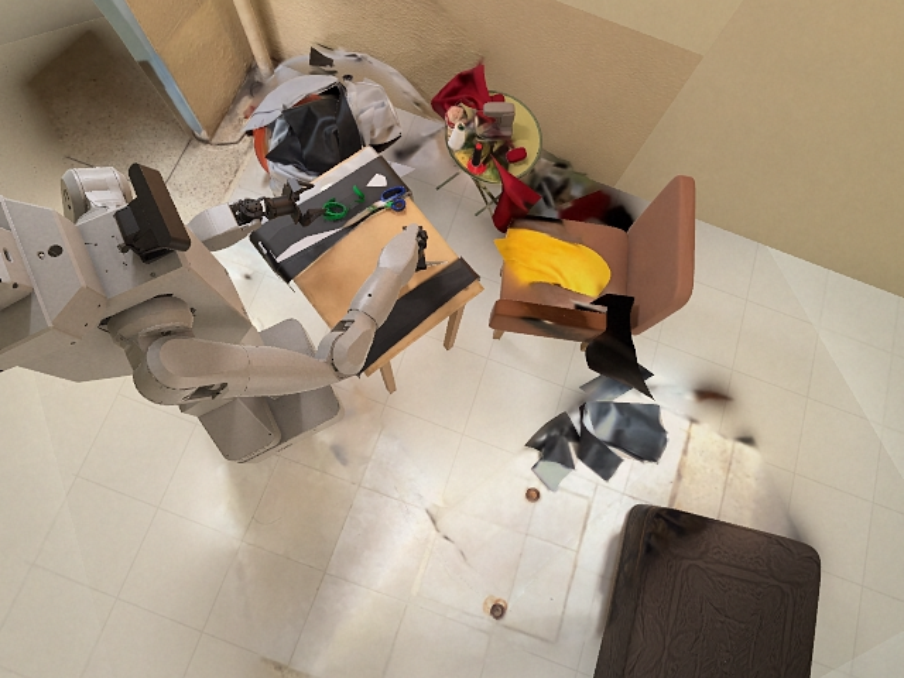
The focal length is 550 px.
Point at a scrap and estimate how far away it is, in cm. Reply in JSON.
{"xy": [567, 444], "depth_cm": 262.7}
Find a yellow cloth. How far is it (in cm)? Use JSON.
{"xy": [577, 271], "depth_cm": 230.1}
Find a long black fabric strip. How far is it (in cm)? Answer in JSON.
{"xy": [276, 232], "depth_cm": 183.4}
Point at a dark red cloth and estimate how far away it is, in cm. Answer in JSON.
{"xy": [517, 191], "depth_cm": 216.0}
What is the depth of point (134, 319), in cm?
105.3
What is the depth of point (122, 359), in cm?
124.1
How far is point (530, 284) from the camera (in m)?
2.280
